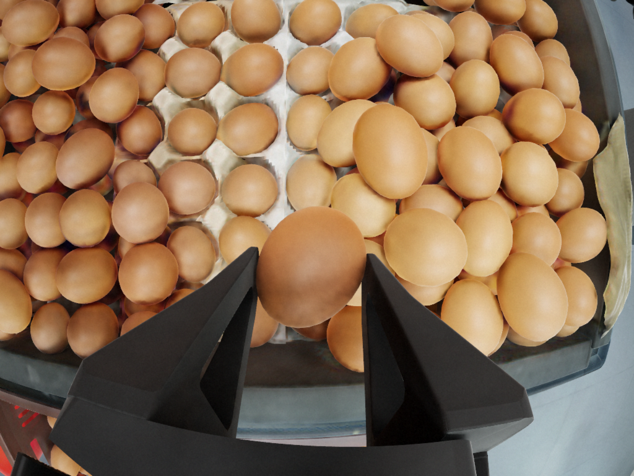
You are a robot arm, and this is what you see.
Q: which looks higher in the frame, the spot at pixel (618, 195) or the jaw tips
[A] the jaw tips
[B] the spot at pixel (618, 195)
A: [B] the spot at pixel (618, 195)
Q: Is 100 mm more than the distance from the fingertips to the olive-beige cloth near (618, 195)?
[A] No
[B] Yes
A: [A] No
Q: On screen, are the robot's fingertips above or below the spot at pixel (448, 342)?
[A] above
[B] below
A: [A] above
